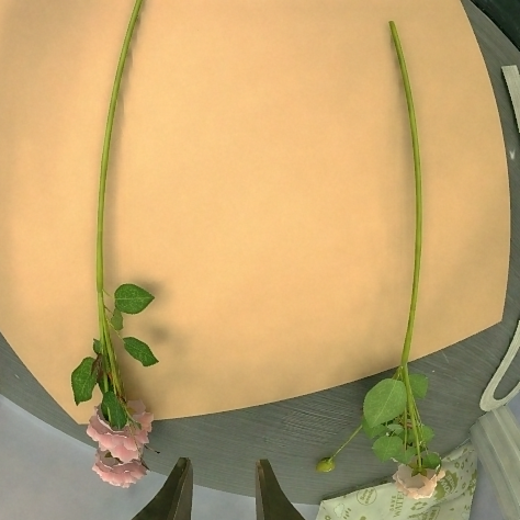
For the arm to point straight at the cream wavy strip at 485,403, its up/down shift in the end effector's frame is 83 millimeters down.
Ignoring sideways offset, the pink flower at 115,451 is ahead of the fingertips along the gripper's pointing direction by 114 millimeters.
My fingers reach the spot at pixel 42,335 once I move 209 millimeters to the left, 32 millimeters up and 138 millimeters forward.
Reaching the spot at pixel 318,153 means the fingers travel 57 millimeters to the right, 178 millimeters up and 55 millimeters forward.
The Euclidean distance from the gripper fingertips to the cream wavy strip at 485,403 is 394 millimeters.
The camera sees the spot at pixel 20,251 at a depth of 209 millimeters.
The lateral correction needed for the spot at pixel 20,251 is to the left.
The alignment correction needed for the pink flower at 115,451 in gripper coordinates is 121 millimeters to the left and 85 millimeters down.
